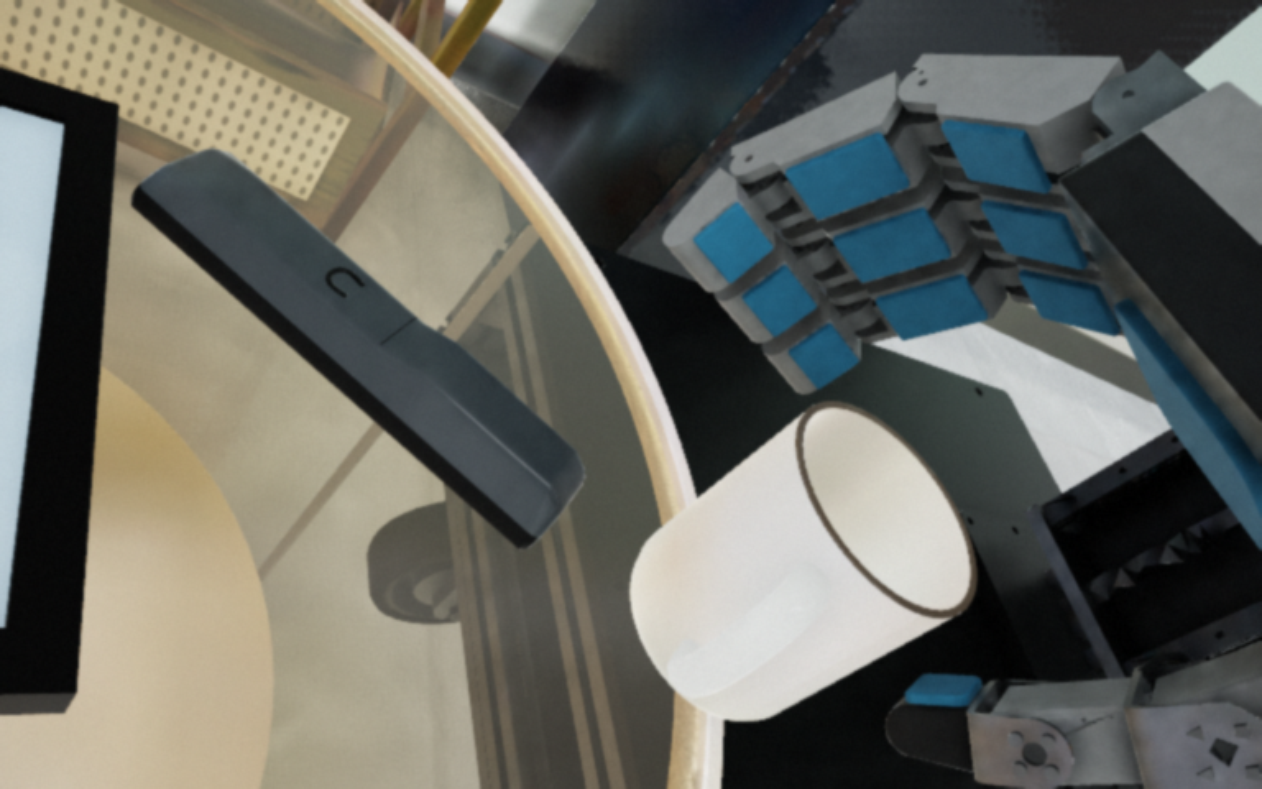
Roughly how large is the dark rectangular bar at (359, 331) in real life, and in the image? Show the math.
Physical span ≈ 17.6 cm
Edges: (168, 162), (563, 512)
Span in pixels = sqrt((563 - 168)^2 + (512 - 162)^2) = 528 px
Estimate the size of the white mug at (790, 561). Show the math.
Physical span ≈ 11.8 cm
Edges: (642, 642), (939, 481)
Span in pixels = sqrt((939 - 642)^2 + (642 - 481)^2) = 338 px
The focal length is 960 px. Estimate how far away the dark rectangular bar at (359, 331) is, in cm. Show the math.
Depth = focal length * physical span / span in pixels = 960 * 17.6 / 528 = 32.0 cm
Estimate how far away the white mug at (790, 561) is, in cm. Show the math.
Depth = focal length * physical span / span in pixels = 960 * 11.8 / 338 = 33.5 cm
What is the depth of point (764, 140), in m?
0.303
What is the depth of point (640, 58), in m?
1.065
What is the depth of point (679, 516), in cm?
34.4
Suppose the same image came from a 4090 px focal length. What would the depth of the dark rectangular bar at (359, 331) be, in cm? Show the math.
Depth = focal length * physical span / span in pixels = 4090 * 17.6 / 528 = 136.3 cm
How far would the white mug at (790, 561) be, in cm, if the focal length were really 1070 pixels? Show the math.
Depth = focal length * physical span / span in pixels = 1070 * 11.8 / 338 = 37.4 cm
